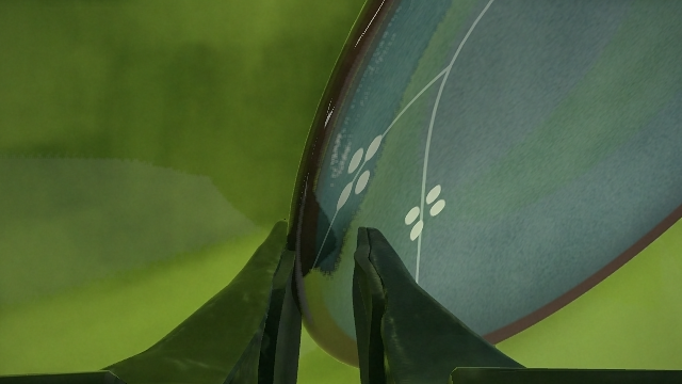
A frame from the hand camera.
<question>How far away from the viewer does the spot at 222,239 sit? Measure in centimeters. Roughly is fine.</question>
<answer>Approx. 17cm.</answer>
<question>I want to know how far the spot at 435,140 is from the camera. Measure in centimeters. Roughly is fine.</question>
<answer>Approx. 17cm.</answer>
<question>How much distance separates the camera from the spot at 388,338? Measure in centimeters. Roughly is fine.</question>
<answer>Approx. 9cm.</answer>
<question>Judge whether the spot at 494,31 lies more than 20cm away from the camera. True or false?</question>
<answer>False.</answer>
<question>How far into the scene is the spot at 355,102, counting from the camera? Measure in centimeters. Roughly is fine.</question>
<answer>Approx. 12cm.</answer>
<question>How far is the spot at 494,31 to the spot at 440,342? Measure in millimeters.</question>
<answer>Approx. 87mm.</answer>
